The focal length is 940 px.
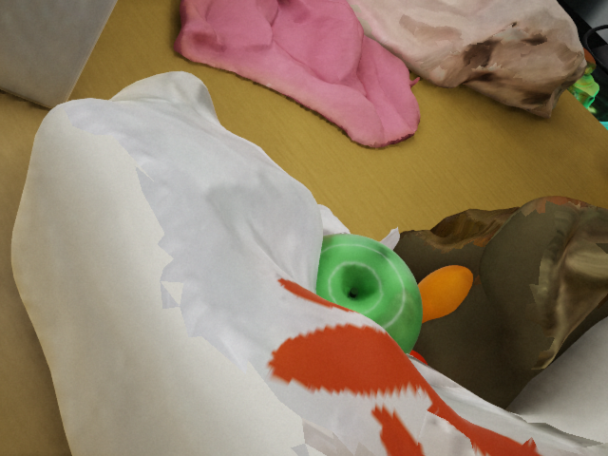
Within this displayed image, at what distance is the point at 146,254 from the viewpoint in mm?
336

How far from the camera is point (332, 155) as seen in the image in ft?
2.224

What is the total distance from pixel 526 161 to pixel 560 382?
341mm

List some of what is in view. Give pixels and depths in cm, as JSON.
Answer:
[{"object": "orange fruit", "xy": [448, 279], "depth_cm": 53.8}, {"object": "pink cloth", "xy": [350, 71], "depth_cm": 74.5}]

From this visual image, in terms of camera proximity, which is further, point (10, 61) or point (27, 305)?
point (10, 61)

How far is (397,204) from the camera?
0.673 m

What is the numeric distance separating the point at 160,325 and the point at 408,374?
100 millimetres

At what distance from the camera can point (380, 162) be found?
70.1cm

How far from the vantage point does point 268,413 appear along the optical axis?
0.300 m

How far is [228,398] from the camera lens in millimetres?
303

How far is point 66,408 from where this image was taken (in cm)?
37.8

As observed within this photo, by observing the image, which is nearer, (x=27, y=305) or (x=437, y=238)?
(x=27, y=305)

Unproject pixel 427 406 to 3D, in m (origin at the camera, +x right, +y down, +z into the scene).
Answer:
(0.047, 0.068, 0.356)

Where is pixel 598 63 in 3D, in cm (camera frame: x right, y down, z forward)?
(37.9, -21.2, 120.1)

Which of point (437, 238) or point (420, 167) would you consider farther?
point (420, 167)

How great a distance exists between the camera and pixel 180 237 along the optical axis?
1.127 ft

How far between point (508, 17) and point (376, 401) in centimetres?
56.0

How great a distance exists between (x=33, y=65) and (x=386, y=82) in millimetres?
333
